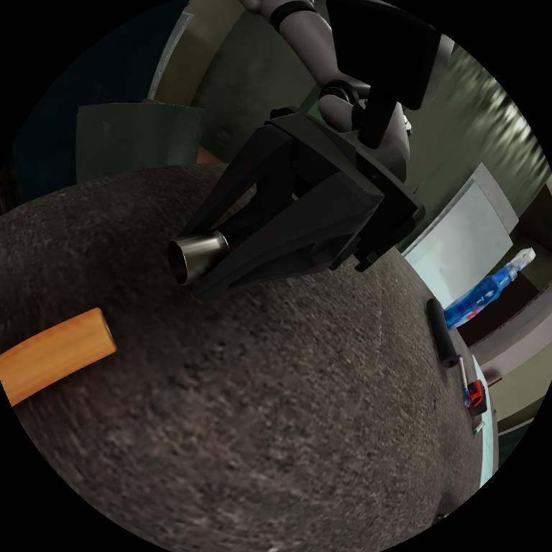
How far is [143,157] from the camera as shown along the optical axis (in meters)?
0.617

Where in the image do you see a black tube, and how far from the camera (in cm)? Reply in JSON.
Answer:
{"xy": [448, 348], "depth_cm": 21.4}

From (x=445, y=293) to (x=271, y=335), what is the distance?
1463mm

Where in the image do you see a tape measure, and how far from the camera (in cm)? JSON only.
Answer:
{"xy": [476, 385], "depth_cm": 20.5}

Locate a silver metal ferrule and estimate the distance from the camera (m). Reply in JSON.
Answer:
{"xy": [195, 261], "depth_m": 0.071}

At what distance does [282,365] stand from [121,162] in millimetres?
905

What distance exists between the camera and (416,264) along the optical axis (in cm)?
108.4

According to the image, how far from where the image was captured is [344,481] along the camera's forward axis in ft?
0.237

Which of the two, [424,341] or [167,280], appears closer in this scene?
[167,280]

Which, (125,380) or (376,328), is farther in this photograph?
(376,328)

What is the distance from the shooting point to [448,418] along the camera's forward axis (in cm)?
15.5

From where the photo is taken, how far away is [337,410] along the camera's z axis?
0.346ft

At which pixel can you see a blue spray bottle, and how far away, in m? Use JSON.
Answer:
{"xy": [472, 307], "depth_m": 0.248}

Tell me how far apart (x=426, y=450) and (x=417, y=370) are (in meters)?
0.097

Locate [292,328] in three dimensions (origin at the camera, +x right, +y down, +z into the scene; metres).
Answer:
(0.011, 0.034, 0.131)

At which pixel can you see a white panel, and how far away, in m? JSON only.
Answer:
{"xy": [479, 173], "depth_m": 0.732}

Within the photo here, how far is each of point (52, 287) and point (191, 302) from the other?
8.5 cm

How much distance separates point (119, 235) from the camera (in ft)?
0.333

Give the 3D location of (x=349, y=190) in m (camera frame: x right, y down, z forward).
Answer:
(0.027, -0.032, 0.067)

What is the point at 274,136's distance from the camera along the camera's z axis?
0.252 feet

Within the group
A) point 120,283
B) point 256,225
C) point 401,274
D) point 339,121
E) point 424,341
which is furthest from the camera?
point 401,274

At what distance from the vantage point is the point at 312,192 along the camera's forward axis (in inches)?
2.78
